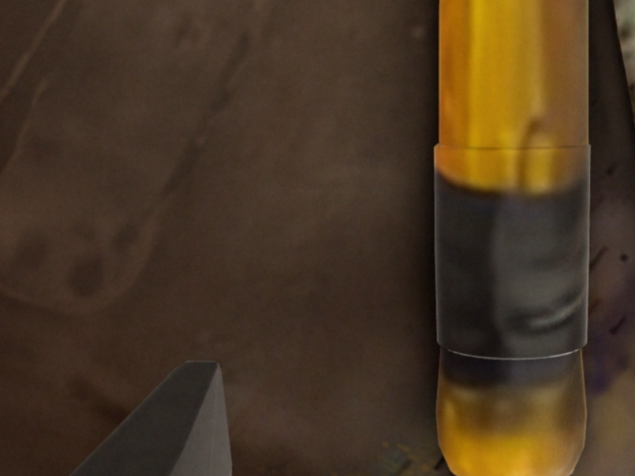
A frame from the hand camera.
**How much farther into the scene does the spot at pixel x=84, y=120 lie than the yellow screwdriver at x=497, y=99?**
0.021 m, approximately.

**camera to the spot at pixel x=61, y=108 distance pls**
About 0.148 m.

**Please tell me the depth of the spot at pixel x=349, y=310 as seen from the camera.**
It's roughly 0.148 m from the lens.

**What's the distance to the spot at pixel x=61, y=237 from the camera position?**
Depth: 0.150 m.

